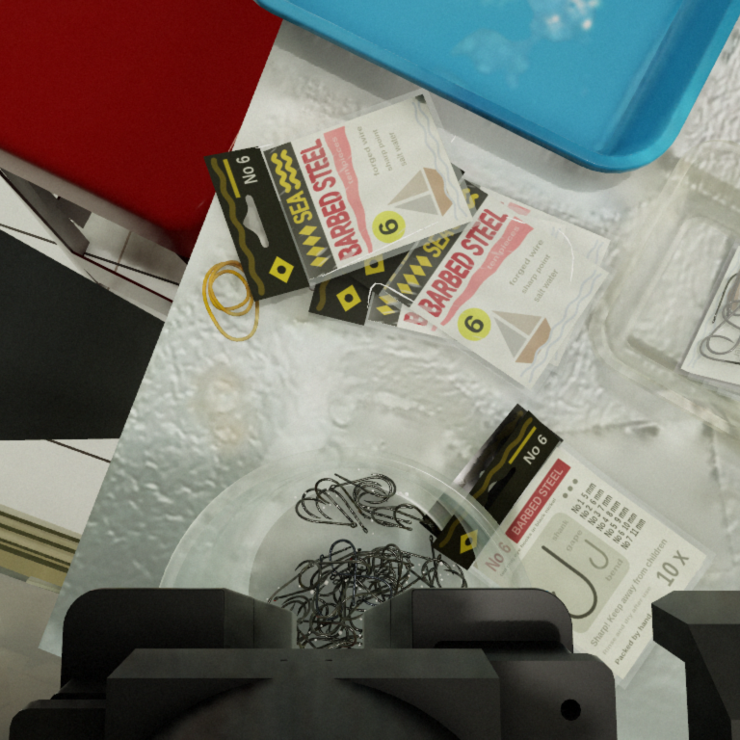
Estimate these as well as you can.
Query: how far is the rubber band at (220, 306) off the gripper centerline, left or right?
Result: Looks like 0.054 m to the left.
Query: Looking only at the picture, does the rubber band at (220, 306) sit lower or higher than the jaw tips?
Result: The rubber band at (220, 306) is higher in the picture.
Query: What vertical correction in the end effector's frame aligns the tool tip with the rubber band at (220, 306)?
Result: In the end effector's frame, the vertical correction needed to align with the rubber band at (220, 306) is 0.114 m up.
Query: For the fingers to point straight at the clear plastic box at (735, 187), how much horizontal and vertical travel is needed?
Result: Move 0.176 m to the right and 0.164 m up to align with the clear plastic box at (735, 187).
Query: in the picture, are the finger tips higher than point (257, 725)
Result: Yes.
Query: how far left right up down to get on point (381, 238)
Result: 0.020 m to the right and 0.143 m up.
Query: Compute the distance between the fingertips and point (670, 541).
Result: It measures 0.169 m.
